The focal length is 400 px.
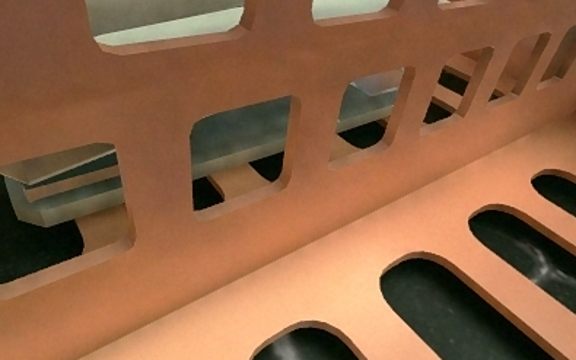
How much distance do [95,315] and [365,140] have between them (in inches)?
2.94

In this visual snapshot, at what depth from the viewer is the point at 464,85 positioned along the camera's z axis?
13.7cm

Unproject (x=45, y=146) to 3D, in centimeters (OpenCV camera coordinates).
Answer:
(-1.9, -0.3, 3.2)

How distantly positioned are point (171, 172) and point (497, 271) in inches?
2.19

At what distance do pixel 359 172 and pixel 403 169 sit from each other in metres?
0.013

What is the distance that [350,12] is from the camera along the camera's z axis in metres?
0.079

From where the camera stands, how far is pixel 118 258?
43 millimetres

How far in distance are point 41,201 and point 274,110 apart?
4.8 cm

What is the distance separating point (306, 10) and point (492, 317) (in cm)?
5.7

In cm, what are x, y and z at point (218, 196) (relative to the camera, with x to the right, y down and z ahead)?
(-1.4, 0.3, 8.1)

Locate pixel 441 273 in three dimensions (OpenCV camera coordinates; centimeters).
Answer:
(2.7, 1.6, 7.2)

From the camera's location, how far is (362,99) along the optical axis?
0.324ft

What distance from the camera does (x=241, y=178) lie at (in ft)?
0.256

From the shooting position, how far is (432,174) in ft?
0.266

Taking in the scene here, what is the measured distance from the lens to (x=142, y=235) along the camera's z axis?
43 millimetres

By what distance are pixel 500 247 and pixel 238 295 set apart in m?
0.053

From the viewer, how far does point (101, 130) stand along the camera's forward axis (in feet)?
0.110

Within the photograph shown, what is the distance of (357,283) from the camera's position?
0.062 metres

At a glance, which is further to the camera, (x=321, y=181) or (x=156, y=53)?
(x=321, y=181)
